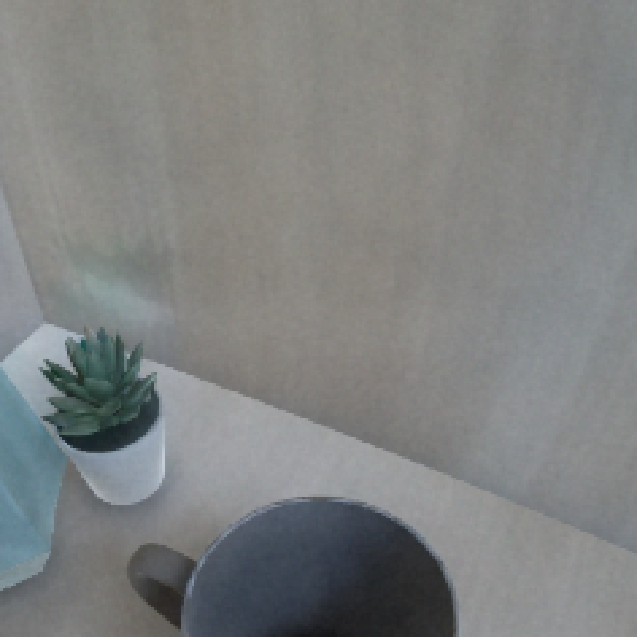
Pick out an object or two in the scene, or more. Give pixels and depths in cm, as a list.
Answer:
- grey mug (314, 619): 23.5 cm
- small potted succulent (122, 438): 26.2 cm

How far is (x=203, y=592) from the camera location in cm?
17.0

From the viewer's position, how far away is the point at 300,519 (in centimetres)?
19.3

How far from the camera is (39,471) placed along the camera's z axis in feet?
0.776

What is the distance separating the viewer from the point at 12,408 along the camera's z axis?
222mm

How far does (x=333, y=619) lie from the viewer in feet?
0.759

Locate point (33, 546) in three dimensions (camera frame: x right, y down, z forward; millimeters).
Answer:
(-127, 101, 219)

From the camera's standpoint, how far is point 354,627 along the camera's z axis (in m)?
0.226

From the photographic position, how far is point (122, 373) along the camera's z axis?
0.266 metres

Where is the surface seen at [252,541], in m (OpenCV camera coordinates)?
(-0.022, 0.077, 0.188)

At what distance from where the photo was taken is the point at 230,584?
0.189 meters
